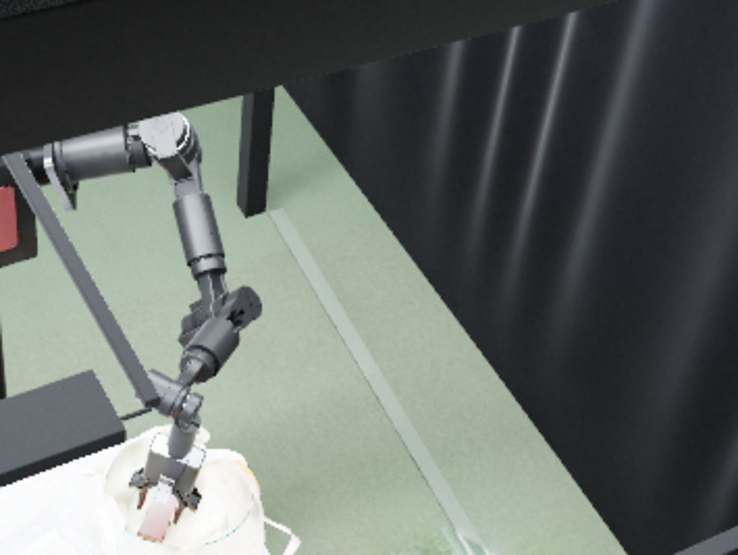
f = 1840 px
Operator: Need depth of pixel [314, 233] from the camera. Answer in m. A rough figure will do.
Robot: 4.9
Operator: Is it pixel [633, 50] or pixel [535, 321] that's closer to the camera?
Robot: pixel [633, 50]
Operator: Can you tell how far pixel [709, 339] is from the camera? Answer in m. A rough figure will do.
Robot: 3.7
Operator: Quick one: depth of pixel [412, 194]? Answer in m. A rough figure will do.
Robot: 4.7
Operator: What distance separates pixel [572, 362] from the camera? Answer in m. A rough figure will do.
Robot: 4.3
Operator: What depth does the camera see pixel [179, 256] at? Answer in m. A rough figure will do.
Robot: 4.8
